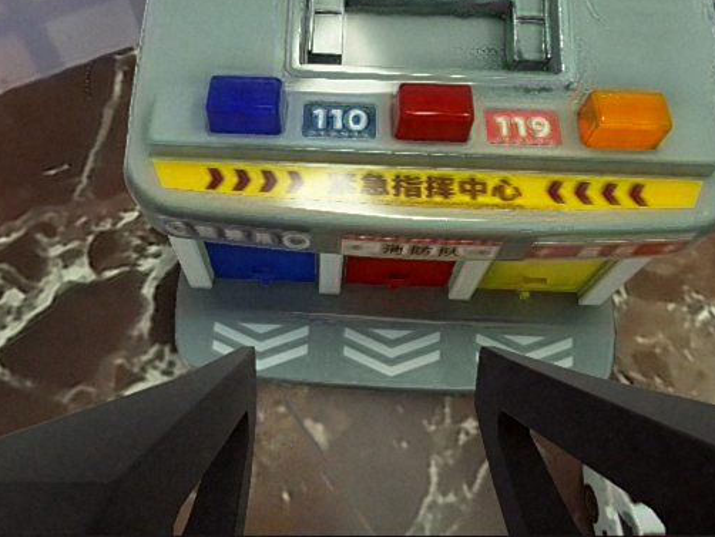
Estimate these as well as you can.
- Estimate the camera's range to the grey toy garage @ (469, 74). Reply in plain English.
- I'd estimate 231 mm.
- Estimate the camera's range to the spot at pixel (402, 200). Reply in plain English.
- I'd estimate 220 mm.
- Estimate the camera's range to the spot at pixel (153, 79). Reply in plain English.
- I'd estimate 224 mm.
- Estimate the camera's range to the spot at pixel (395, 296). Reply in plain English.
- I'd estimate 325 mm.
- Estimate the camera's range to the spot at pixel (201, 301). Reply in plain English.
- I'd estimate 316 mm.
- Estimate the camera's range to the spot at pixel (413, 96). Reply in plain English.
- I'd estimate 212 mm.
